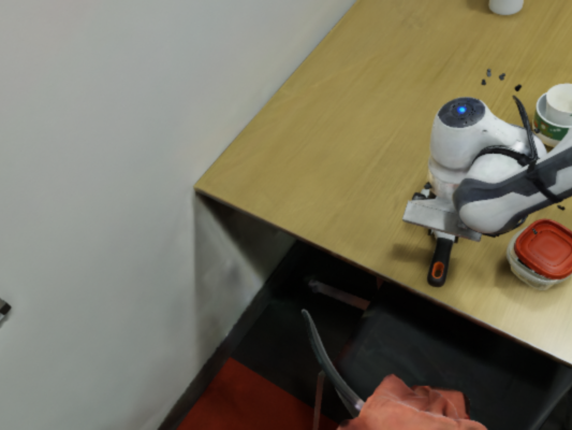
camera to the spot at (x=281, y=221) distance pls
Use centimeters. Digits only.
134
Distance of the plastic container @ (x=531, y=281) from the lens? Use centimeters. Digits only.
112
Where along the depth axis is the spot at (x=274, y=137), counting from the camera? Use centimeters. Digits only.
150
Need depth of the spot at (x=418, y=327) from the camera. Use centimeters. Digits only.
142
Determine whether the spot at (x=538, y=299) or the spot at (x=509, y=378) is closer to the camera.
spot at (x=538, y=299)
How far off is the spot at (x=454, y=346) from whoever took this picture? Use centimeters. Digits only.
138
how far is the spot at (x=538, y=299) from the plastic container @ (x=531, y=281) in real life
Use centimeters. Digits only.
4
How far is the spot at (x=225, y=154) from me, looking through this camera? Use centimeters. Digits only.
149
